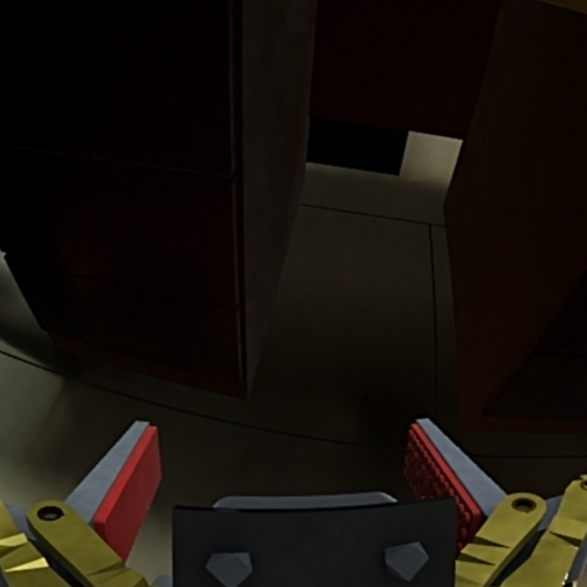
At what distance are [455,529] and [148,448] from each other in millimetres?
117

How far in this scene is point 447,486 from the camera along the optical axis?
116 millimetres

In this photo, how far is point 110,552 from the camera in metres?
0.077

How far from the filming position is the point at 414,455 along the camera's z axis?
0.145 meters

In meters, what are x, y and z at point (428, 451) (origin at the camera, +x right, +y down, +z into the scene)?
(0.041, 0.050, 0.134)

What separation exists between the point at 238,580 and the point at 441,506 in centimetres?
2.0

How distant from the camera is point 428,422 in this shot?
15.1cm

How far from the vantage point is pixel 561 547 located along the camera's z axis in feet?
0.240

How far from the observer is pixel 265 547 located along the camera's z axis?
0.130 feet

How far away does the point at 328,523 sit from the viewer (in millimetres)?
40

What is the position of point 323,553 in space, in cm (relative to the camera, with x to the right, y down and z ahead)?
(0.3, 2.5, 4.0)

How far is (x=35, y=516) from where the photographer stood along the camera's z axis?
8.3cm

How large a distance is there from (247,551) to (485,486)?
0.300 ft

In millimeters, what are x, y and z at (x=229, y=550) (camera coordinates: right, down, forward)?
(-6, 25, 39)

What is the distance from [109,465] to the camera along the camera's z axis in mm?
118
